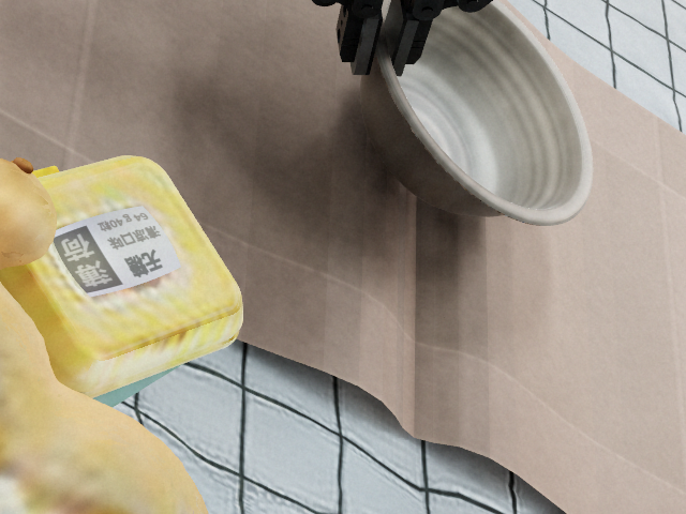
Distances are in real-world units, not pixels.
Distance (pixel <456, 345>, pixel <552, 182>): 96 mm.
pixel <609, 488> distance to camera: 1021 mm.
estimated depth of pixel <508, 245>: 1055 mm.
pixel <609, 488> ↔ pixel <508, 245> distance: 119 mm.
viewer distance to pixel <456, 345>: 992 mm.
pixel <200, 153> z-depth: 960 mm.
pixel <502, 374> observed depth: 998 mm.
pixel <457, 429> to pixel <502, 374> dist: 48 mm.
